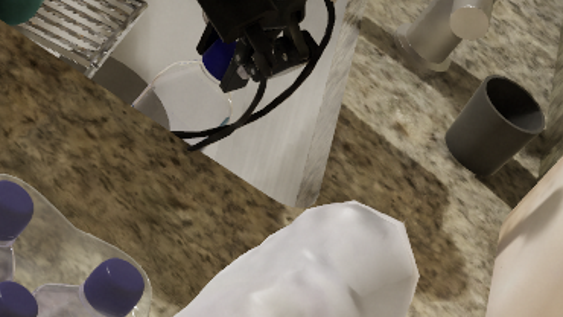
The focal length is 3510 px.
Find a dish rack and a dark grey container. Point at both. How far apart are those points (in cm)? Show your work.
Dish rack: pixel (105, 48), depth ≈ 251.4 cm
Dark grey container: pixel (499, 137), depth ≈ 260.2 cm
Difference in the image plane ≈ 29.4 cm
Depth difference = 260.2 - 251.4 = 8.8 cm
Distance = √(difference in the image plane² + depth difference²) = √(29.4² + 8.8²) = 30.7 cm
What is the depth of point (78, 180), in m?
2.325
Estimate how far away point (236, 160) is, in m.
2.826
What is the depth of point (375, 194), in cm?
252.9
